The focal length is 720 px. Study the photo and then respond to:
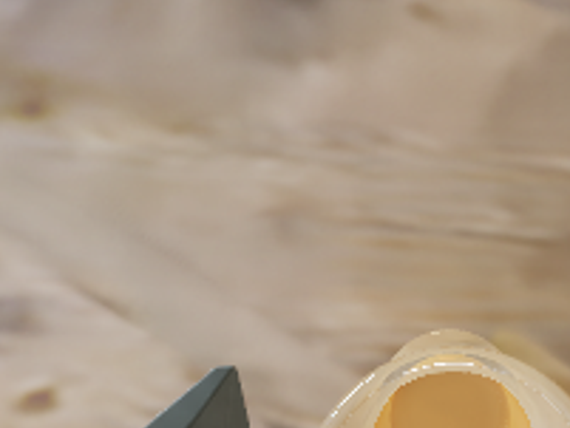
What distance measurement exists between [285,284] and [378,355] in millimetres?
28

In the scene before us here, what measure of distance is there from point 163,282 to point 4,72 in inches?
2.63

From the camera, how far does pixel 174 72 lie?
18.9 centimetres

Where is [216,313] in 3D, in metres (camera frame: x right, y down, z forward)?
(-0.014, 0.023, 0.184)

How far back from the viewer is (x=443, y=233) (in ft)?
0.568

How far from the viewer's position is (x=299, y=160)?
0.181m

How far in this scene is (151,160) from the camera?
189mm

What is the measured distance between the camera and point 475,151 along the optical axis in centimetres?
17.2

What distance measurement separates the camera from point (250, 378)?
0.596 feet

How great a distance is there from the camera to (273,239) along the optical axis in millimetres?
182

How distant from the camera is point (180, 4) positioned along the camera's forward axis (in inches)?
7.46

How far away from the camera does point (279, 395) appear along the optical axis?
180mm

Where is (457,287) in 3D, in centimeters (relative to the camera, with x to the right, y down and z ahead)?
(4.3, 1.8, 17.2)

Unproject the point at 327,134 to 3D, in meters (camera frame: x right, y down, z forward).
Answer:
(0.012, -0.020, 0.180)
